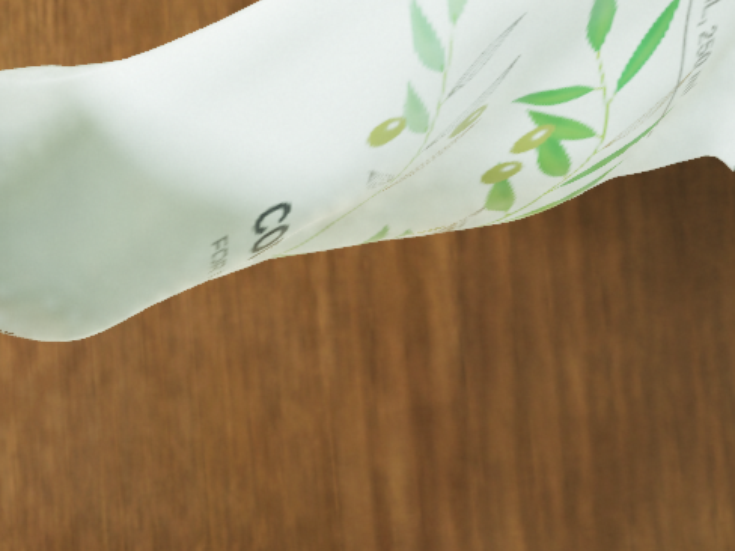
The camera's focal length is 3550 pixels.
1. Tell me how far into the scene the white squeeze tube near (667, 57) sits, measured from the camera. I need it in cm. Use a full sentence.
The estimated depth of the white squeeze tube near (667, 57) from the camera is 35.6 cm.
2. Which is nearest the camera out of the point at (436, 62) and the point at (301, 389)? Use a full sentence.
For the point at (436, 62) versus the point at (301, 389), closer to the camera is the point at (436, 62).
3. What's the length of the vector from the white squeeze tube near (667, 57) to the point at (446, 333) in cm? Use a full sentence.
The actual distance between the white squeeze tube near (667, 57) and the point at (446, 333) is close to 23.6 cm.
4. Estimate how far the point at (542, 435) lies from the point at (451, 268) in the physical scene. I need it in cm. Reply in plain English.
Straight-line distance, the point at (451, 268) to the point at (542, 435): 3.2 cm.
5. Which of the point at (446, 333) or the point at (683, 56) is the shorter distance from the camera? Use a full sentence.
In the depth comparison of the point at (446, 333) and the point at (683, 56), the closer one is the point at (683, 56).
6. Tell me how far into the scene the point at (12, 321) sits, measured from the camera. I need it in cm. Use a full sentence.
Measured from the camera, the point at (12, 321) is 31.3 cm away.
7. Tell me how far into the scene the point at (542, 435) sits, measured from the camera. I need it in cm. Use a full sentence.
The camera is separated from the point at (542, 435) by 58.6 cm.
